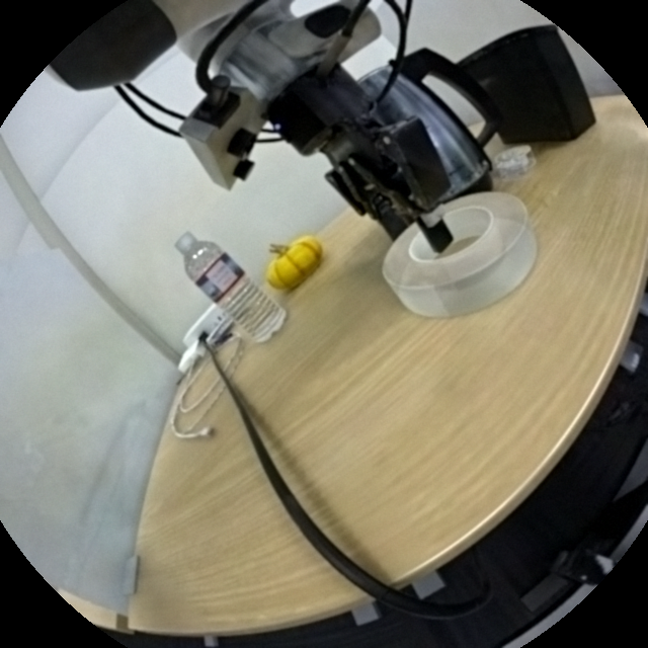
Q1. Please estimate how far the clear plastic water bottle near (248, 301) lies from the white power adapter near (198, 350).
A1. 352 mm

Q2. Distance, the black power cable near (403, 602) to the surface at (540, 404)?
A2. 103 mm

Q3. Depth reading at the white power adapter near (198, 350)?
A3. 598 mm

